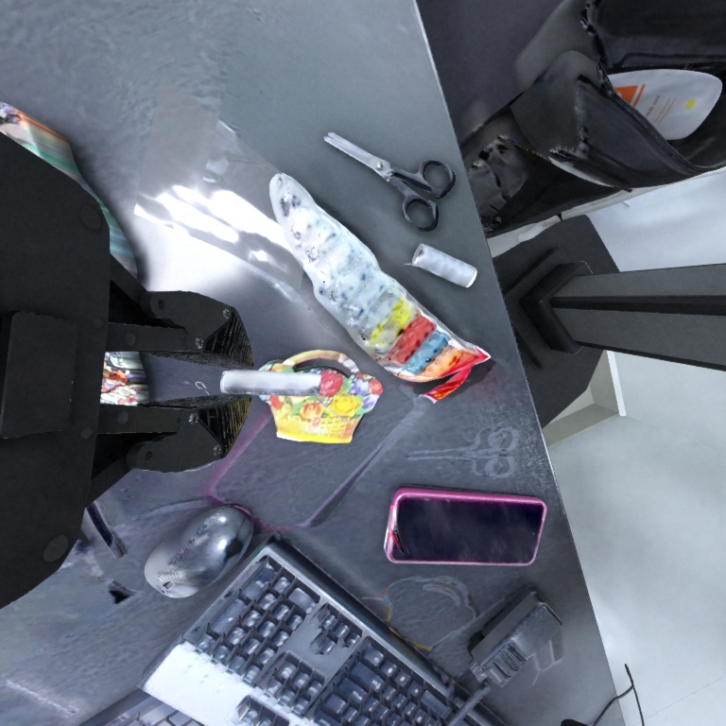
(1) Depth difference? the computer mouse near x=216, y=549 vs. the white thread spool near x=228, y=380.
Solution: approximately 9.6 centimeters
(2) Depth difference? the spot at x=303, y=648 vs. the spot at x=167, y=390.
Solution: approximately 4.5 centimeters
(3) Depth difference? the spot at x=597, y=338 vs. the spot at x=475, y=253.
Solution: approximately 40.1 centimeters
